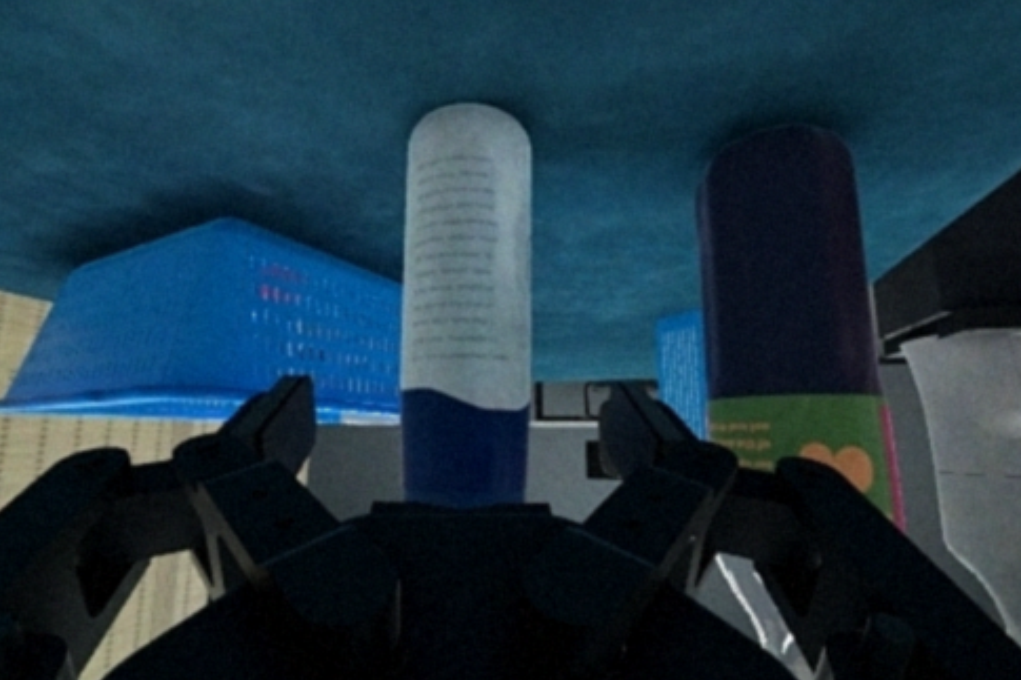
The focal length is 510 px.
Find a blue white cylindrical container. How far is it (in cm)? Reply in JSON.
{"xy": [478, 302], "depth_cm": 17.5}
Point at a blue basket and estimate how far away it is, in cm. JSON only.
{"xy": [173, 300], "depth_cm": 27.3}
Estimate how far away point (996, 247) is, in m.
0.495
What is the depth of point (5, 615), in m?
0.062
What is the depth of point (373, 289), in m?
0.375
